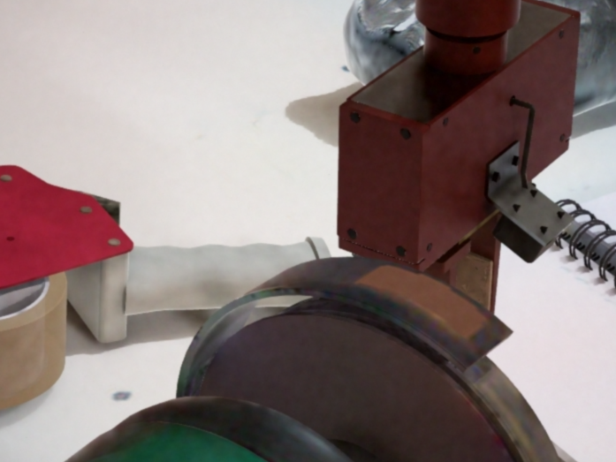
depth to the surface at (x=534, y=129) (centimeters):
105.6
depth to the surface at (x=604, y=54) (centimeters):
138.7
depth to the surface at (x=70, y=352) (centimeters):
120.7
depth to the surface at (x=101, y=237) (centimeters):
119.4
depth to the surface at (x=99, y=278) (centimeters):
119.1
